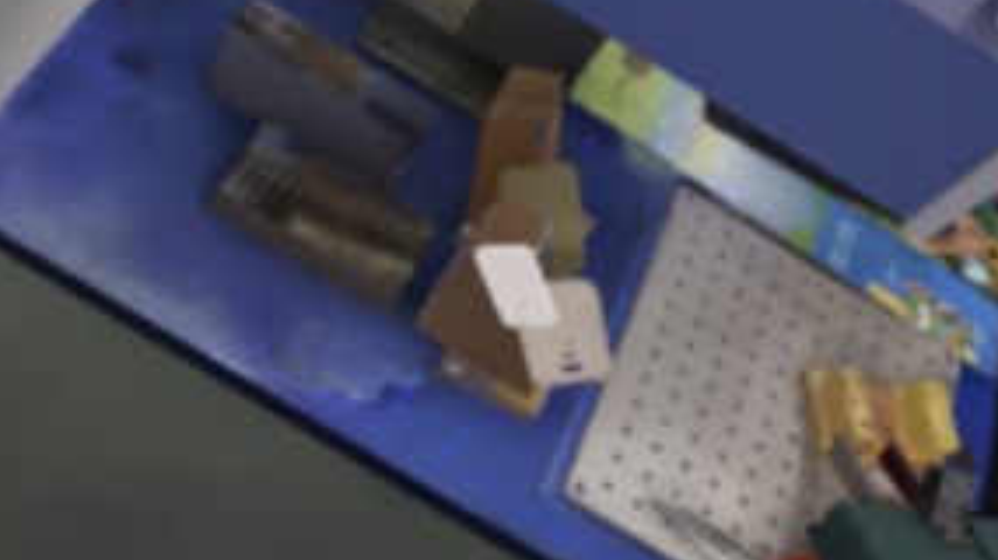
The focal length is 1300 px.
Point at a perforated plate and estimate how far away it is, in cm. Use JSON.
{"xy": [684, 418], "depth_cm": 92.2}
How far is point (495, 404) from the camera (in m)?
0.879
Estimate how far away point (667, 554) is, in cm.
86.1
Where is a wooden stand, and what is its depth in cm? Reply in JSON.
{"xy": [488, 327], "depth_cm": 84.0}
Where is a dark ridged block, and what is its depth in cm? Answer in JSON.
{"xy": [299, 211], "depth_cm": 87.0}
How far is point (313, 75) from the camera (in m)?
0.881
